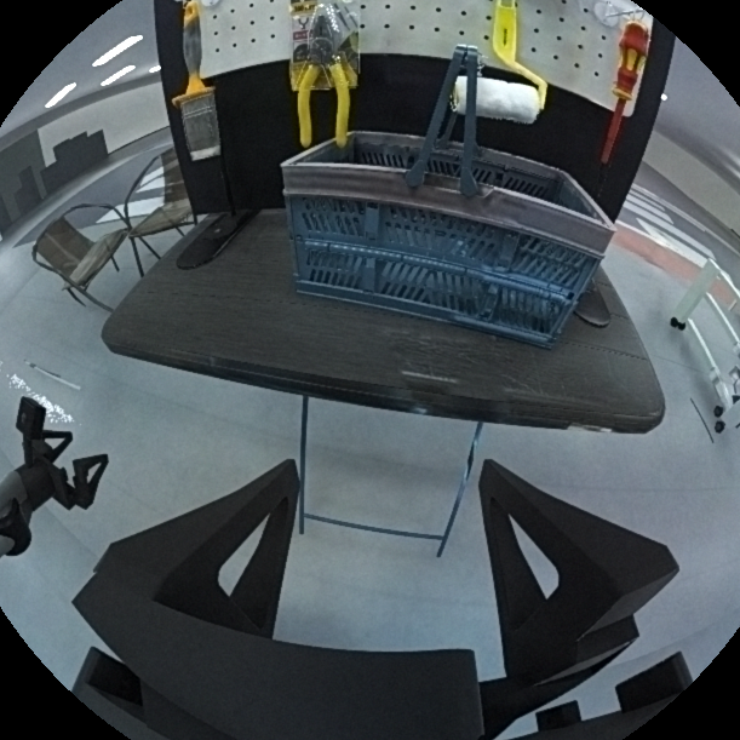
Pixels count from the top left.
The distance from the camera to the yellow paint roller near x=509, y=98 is 17.9 cm.
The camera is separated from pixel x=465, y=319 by 30.2 cm.
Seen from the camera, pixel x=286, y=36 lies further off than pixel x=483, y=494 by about 10.7 cm.
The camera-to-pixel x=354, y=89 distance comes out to 29.9 cm.
